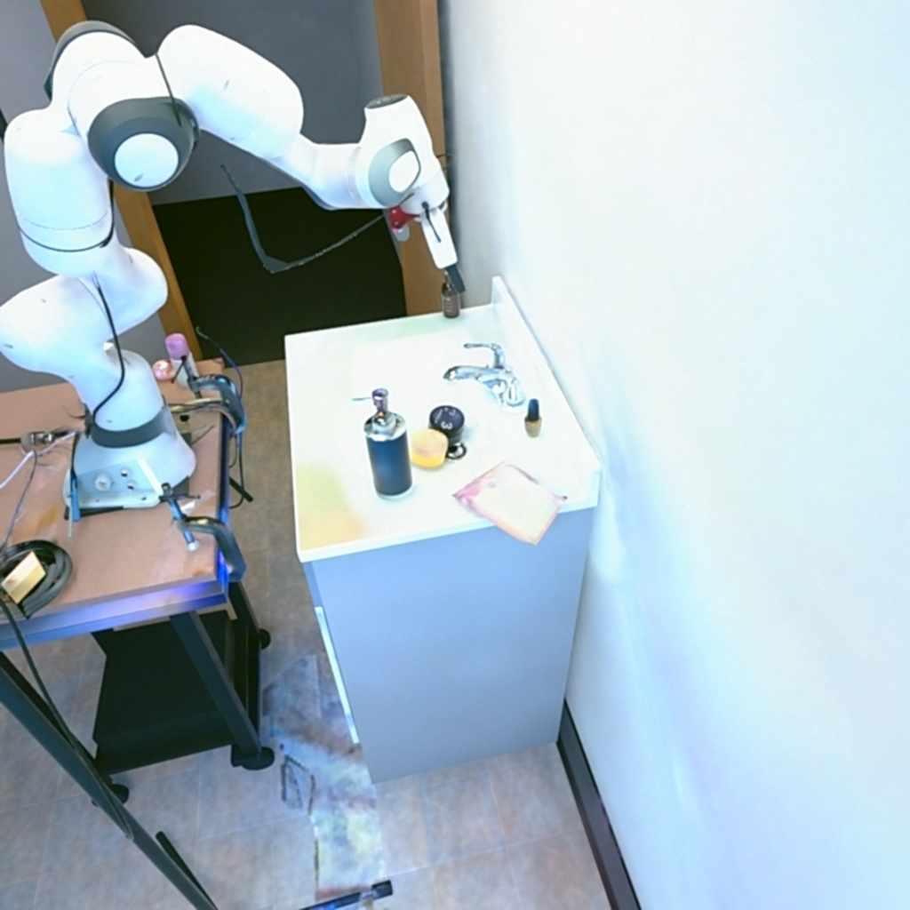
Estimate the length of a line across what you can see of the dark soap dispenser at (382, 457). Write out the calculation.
Actual size ≈ 6.3 cm
Edge pixels: (368, 460), (409, 454)
Size in the image = √((409 - 368)² + (460 - 454)²) = 41 px
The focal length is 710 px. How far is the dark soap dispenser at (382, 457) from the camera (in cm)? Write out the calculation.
Depth = focal length · actual size / size in the image = 710 · 6.3 / 41 = 109.1 cm
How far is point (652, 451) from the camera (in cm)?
89.0
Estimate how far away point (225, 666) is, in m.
1.663
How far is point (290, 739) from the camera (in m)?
1.767
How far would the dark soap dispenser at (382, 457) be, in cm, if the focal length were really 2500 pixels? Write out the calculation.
Depth = focal length · actual size / size in the image = 2500 · 6.3 / 41 = 384.1 cm
